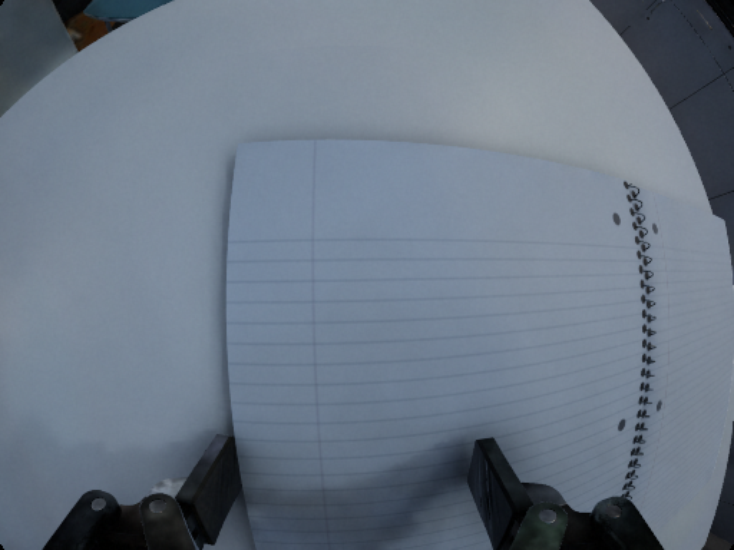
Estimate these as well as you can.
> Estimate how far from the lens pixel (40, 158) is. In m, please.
0.102 m.
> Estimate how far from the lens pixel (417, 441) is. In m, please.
0.102 m.
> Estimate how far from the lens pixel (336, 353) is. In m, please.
0.103 m.
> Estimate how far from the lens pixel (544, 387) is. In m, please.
0.110 m.
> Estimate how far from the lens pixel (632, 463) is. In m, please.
0.114 m.
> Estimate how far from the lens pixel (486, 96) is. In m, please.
0.133 m.
